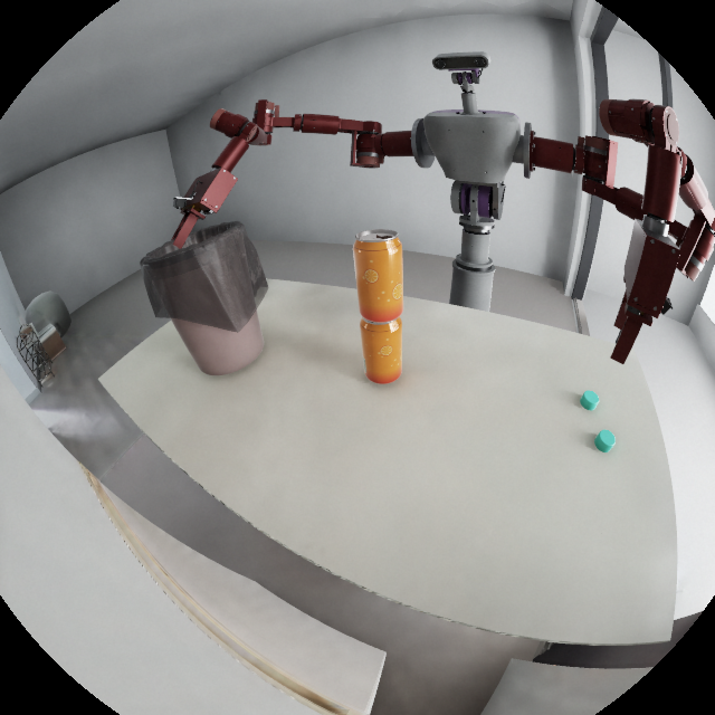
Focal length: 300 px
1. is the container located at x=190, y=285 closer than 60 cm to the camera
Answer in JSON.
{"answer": true}
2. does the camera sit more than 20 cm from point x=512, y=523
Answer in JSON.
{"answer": true}
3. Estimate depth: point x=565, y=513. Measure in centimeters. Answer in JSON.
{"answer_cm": 26.6}
